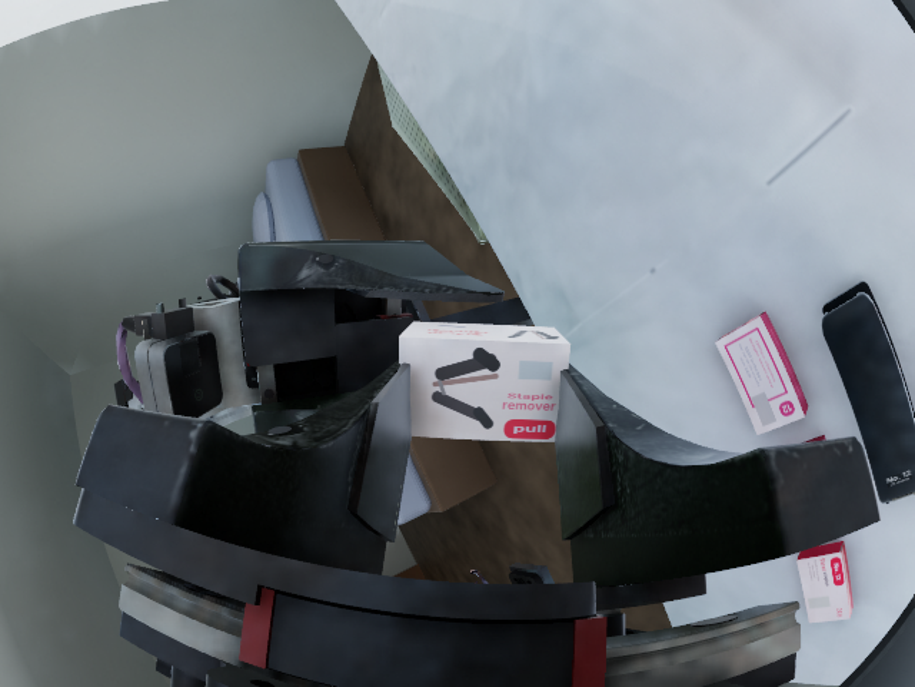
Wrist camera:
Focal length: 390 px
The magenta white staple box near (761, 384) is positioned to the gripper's right.
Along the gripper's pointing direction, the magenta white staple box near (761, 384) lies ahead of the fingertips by 1.9 cm.
